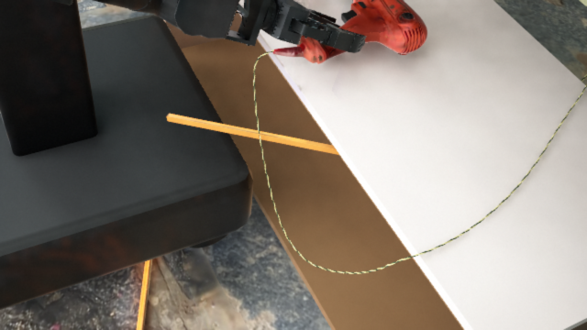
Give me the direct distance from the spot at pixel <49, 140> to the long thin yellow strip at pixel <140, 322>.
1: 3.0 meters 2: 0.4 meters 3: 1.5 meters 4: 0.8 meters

2

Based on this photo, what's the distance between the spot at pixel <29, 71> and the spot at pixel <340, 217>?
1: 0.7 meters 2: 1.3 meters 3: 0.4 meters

1

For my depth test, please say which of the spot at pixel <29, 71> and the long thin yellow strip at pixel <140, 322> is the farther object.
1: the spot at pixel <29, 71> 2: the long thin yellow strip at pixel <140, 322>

2

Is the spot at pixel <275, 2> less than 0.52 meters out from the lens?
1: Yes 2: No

2

